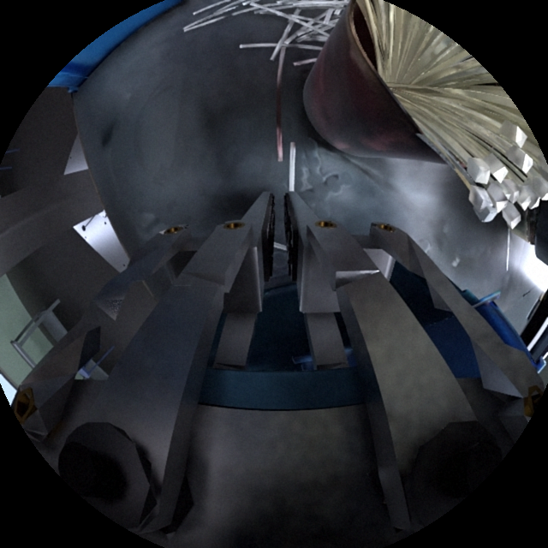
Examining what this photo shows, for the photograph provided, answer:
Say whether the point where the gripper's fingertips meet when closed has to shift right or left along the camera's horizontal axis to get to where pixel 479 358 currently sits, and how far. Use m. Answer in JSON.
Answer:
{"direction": "right", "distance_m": 0.025}

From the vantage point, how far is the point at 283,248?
16.9cm

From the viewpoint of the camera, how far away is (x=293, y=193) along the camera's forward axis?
0.379 feet

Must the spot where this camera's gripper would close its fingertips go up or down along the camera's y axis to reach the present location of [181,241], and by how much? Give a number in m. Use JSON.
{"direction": "down", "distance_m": 0.034}

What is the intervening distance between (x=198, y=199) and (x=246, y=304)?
12.6 cm

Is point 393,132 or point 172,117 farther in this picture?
point 172,117

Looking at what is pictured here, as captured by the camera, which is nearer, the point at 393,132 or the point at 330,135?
the point at 393,132

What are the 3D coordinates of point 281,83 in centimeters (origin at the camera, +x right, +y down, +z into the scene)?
(0.5, -13.6, 10.0)

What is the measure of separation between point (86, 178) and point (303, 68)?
75.0cm

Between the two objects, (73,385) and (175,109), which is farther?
(175,109)

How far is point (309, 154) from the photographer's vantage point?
0.131 meters

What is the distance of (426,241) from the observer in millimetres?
162

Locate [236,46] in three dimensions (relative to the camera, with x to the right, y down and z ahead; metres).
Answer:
(-0.028, -0.172, 0.081)

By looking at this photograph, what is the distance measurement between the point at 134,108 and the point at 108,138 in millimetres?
39

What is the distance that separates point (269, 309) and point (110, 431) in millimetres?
159

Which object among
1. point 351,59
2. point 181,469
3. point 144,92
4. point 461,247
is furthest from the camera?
point 461,247

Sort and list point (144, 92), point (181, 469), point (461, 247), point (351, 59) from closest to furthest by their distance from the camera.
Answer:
point (181, 469) < point (351, 59) < point (144, 92) < point (461, 247)

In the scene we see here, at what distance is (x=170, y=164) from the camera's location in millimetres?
133

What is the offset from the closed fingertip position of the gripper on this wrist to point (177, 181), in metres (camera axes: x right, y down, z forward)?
(-0.082, -0.033, 0.013)

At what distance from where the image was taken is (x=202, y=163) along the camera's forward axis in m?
0.135

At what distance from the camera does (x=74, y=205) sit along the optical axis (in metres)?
0.373

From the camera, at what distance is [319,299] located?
0.059 meters

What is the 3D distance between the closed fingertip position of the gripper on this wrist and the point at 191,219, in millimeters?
80

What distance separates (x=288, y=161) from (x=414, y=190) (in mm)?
114

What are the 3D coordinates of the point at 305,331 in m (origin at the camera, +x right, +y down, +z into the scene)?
(0.022, 0.040, 0.136)

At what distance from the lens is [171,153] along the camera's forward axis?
12.9 centimetres

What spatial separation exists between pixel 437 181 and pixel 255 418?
0.704 feet
